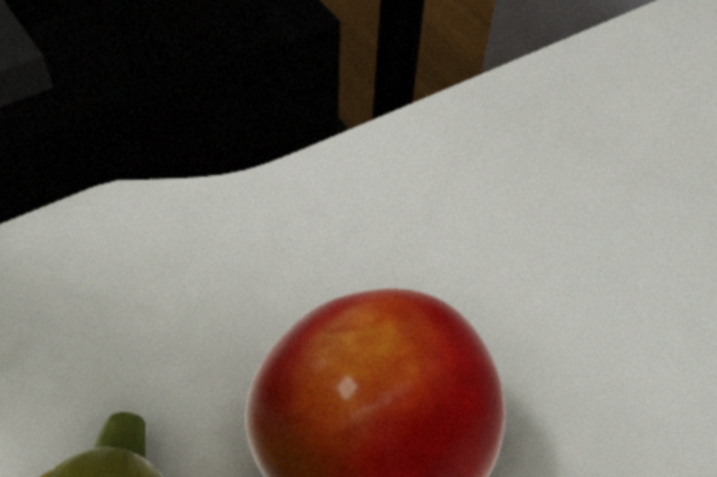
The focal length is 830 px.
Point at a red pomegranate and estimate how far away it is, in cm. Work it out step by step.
Pixel: (338, 425)
Edges: (246, 434), (504, 405)
Size in pixels = √((504 − 246)² + (434 − 405)²) = 260 px
True size ≈ 7.4 cm
Distance from the camera = focal length × true size / size in pixels = 830 × 7.4 / 260 = 23.6 cm
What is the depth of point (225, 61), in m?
0.737
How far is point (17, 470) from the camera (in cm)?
27.9
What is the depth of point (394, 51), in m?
0.807
